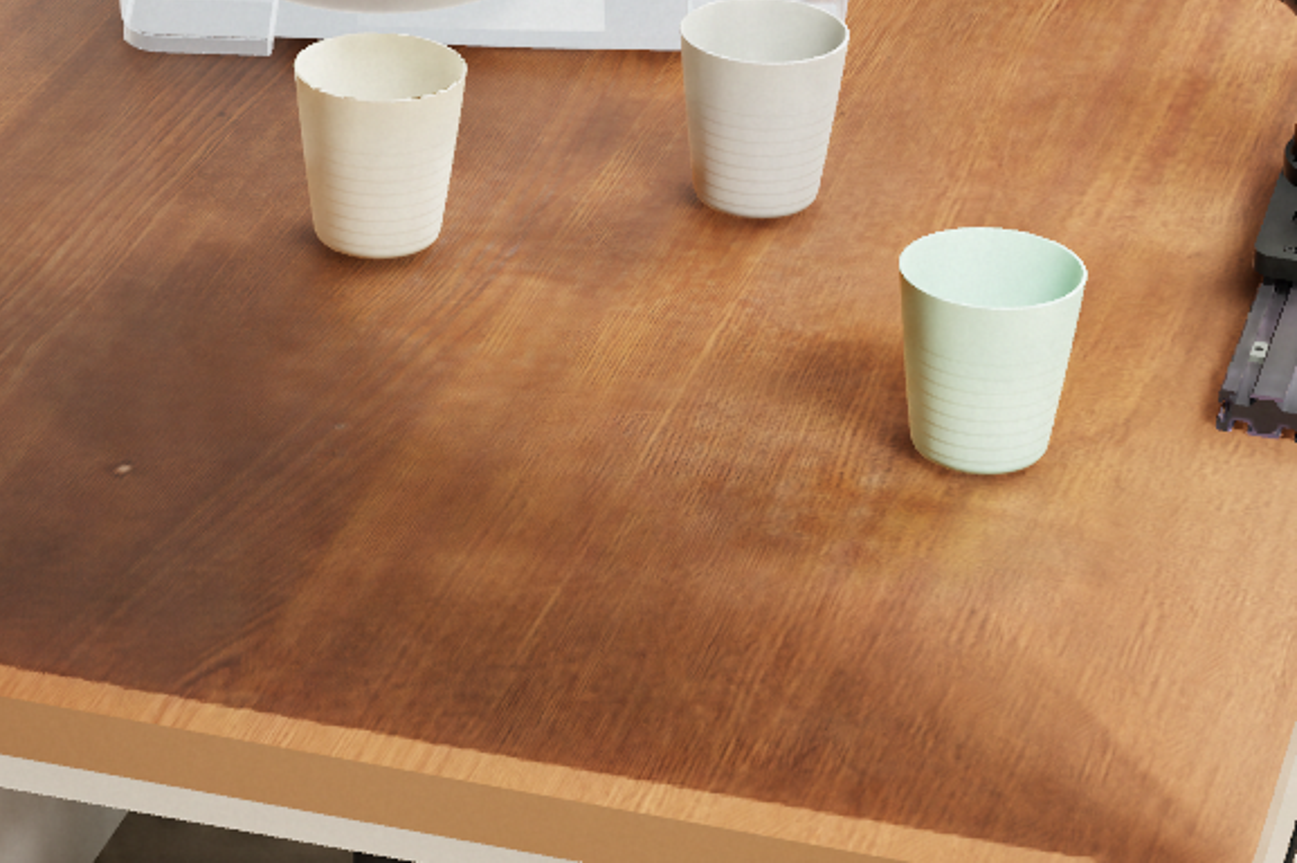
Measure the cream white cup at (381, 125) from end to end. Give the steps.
True size ≈ 10.4 cm
Opposite edges: (381, 34), (381, 258)
Size in the image = 258 - 34 = 224 px
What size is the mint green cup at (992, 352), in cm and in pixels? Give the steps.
True size ≈ 10.4 cm
Opposite edges: (992, 229), (992, 474)
Size in the image = 474 - 229 = 245 px
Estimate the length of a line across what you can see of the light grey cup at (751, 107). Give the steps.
True size ≈ 6.8 cm
Opposite edges: (685, 107), (836, 107)
Size in the image = 836 - 685 = 151 px
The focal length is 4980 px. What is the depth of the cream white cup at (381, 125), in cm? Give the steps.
Distance from the camera = focal length × true size / size in the image = 4980 × 10.4 / 224 = 231.2 cm
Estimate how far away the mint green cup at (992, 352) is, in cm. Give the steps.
Distance from the camera = focal length × true size / size in the image = 4980 × 10.4 / 245 = 211.4 cm
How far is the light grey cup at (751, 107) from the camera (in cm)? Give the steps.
Distance from the camera = focal length × true size / size in the image = 4980 × 6.8 / 151 = 224.3 cm
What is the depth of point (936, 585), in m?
1.970
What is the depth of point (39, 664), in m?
1.899
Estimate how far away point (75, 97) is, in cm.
237.5
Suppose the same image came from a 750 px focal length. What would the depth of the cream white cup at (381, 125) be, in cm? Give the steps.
Distance from the camera = focal length × true size / size in the image = 750 × 10.4 / 224 = 34.8 cm
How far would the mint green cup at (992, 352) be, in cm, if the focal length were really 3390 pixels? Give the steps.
Distance from the camera = focal length × true size / size in the image = 3390 × 10.4 / 245 = 143.9 cm
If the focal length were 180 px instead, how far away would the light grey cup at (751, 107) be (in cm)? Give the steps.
Distance from the camera = focal length × true size / size in the image = 180 × 6.8 / 151 = 8.1 cm
